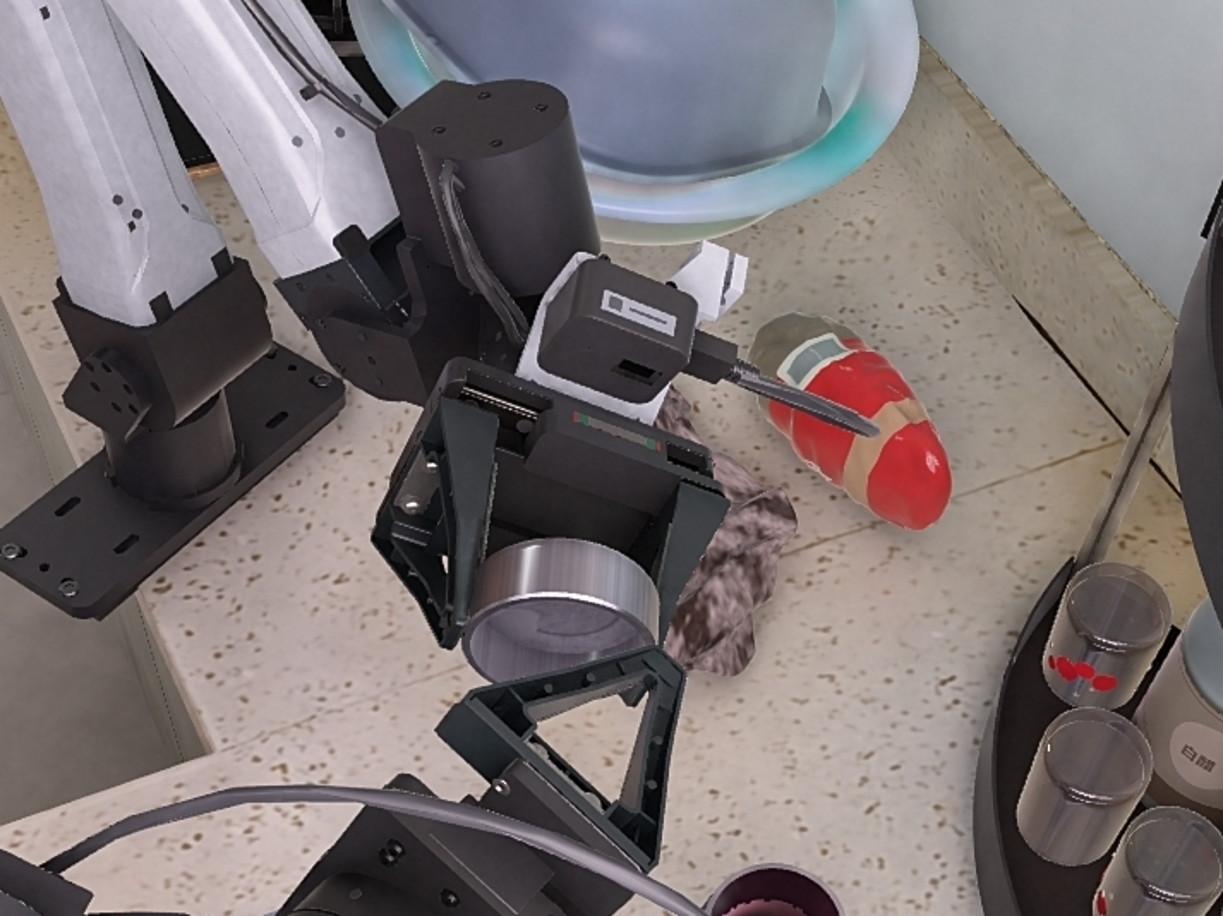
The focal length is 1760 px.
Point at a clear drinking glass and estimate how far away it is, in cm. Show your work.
Location: (1168, 879)
Opposite edges: (1113, 855), (1209, 907)
Size in pixels = √((1209 - 1113)² + (907 - 855)²) = 109 px
Real size ≈ 5.0 cm
Distance = focal length × real size / size in pixels = 1760 × 5.0 / 109 = 80.7 cm
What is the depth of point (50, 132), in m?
0.747
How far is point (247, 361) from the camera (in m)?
0.864
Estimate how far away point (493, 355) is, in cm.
65.8
